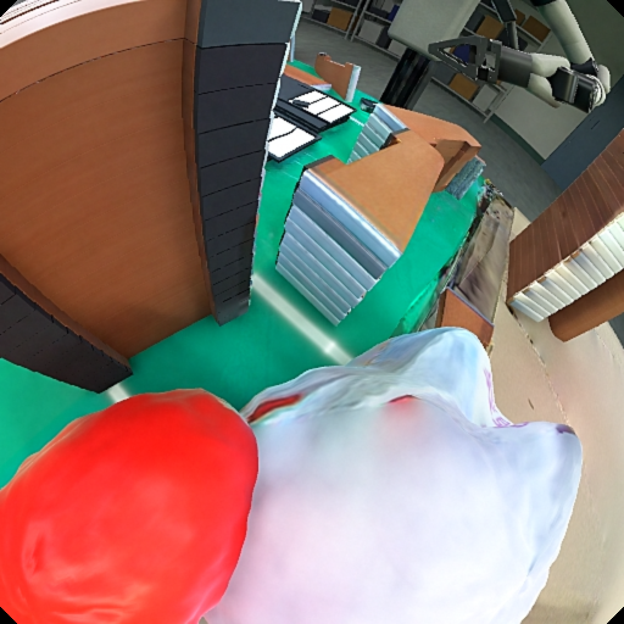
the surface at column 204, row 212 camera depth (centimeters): 11.5
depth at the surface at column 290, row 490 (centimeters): 9.0
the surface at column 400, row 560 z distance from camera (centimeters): 6.0
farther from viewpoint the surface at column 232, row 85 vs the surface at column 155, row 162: surface at column 155, row 162
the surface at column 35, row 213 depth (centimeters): 6.7
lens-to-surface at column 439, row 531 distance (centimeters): 6.4
